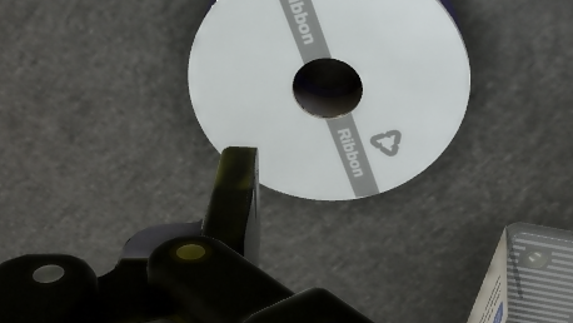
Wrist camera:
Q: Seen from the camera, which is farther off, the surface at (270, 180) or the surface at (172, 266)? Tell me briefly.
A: The surface at (270, 180) is more distant.
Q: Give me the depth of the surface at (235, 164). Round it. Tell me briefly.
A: Around 14 cm.
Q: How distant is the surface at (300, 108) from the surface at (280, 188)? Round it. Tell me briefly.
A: Just about 3 cm.
